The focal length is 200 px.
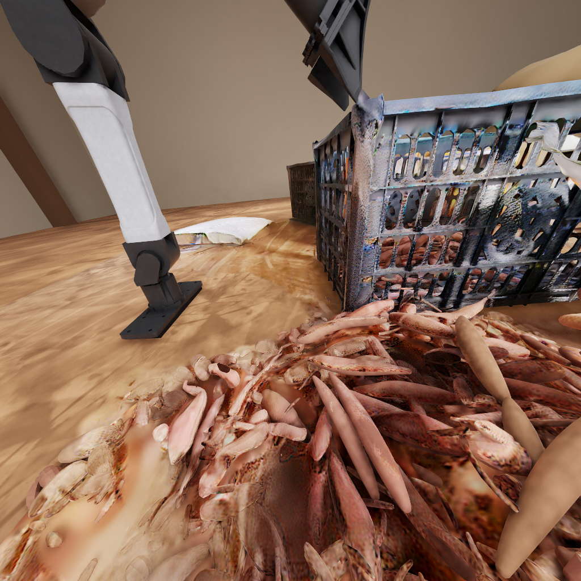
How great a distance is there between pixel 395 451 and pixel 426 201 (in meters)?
0.602

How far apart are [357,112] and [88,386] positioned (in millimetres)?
483

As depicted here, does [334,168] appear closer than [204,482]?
No

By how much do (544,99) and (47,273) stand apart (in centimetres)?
130.6

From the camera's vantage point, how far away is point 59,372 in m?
0.307

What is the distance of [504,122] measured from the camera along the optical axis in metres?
0.213

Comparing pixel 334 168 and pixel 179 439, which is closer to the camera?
pixel 179 439

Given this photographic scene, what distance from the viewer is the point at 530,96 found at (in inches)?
7.69

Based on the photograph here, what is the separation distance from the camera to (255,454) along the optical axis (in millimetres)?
187

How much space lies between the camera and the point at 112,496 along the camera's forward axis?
17.0 centimetres

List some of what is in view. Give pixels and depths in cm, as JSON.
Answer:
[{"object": "root", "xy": [546, 485], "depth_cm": 8.5}, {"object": "white sack", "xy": [236, 232], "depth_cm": 81.6}, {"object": "torn white strip", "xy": [548, 137], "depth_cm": 19.8}]

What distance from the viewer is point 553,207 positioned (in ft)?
0.854

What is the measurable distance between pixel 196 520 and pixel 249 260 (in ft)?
1.933

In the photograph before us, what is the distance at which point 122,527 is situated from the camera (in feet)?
0.516

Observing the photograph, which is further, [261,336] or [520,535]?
[261,336]

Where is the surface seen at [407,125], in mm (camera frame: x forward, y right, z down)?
(213, 126, -178)

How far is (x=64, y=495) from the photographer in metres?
0.174

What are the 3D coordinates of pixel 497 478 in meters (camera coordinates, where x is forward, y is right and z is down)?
(0.095, 0.100, 0.091)
